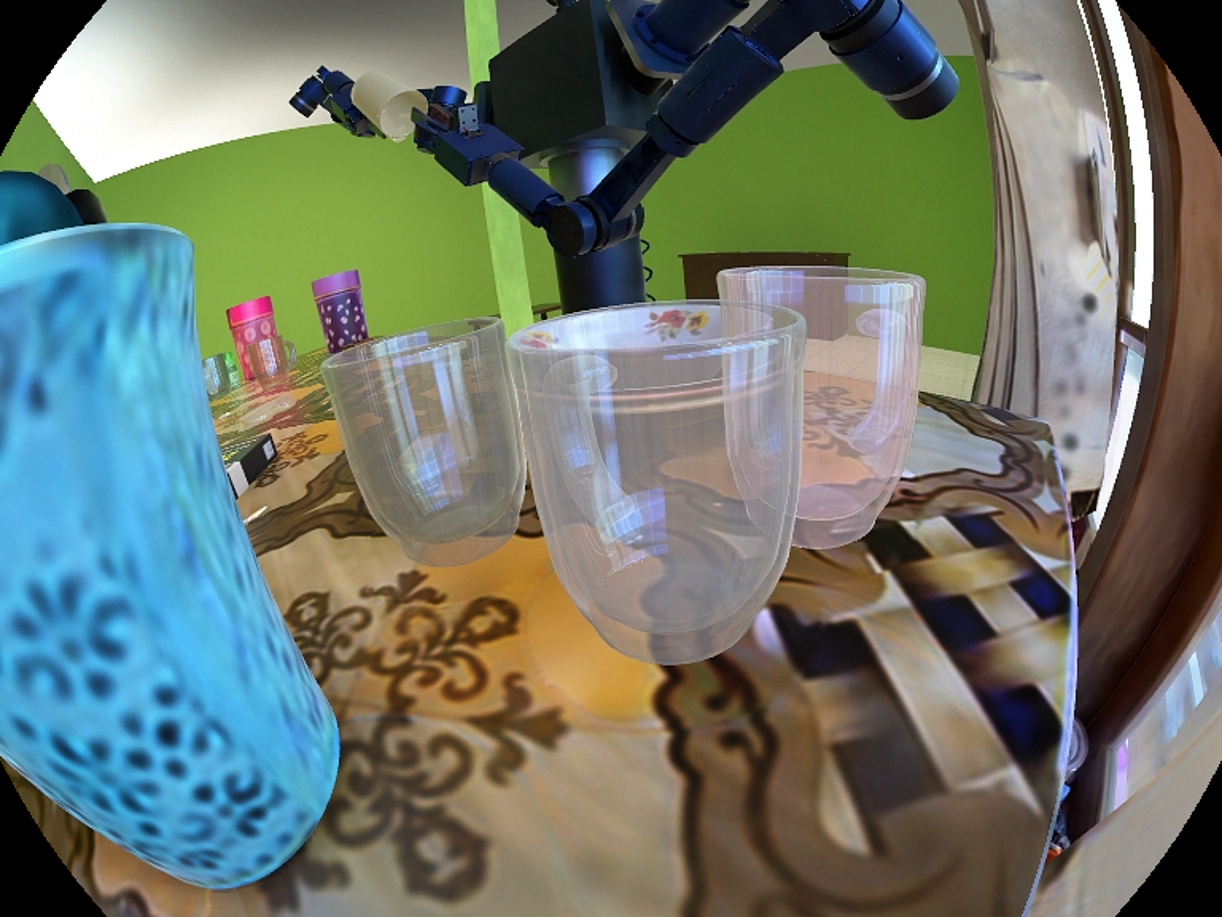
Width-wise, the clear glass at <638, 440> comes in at 6 cm.
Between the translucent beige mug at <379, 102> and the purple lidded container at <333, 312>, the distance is 63 cm.
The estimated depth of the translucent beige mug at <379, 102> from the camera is 46 cm.
